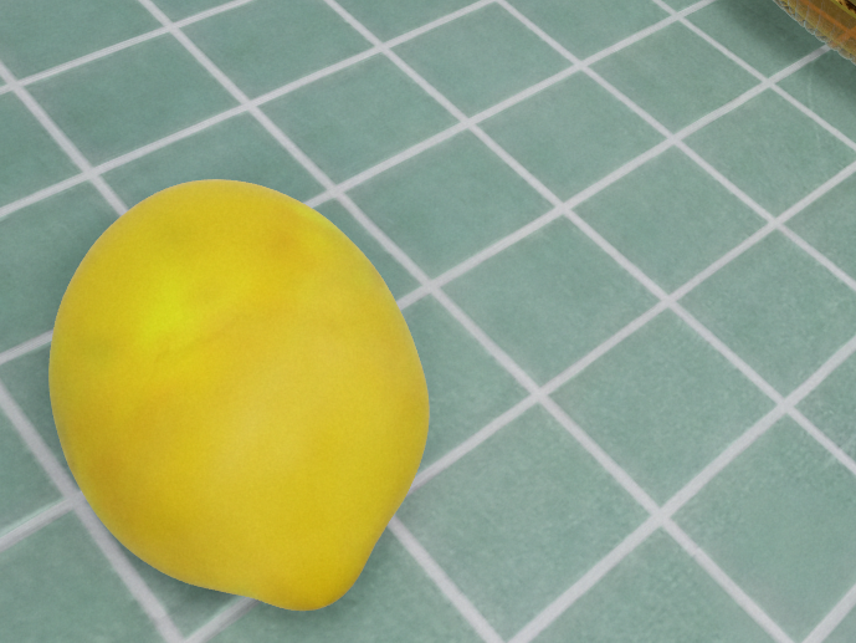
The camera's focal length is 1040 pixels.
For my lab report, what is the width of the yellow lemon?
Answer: 2.7 inches
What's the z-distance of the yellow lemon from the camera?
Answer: 6.6 inches
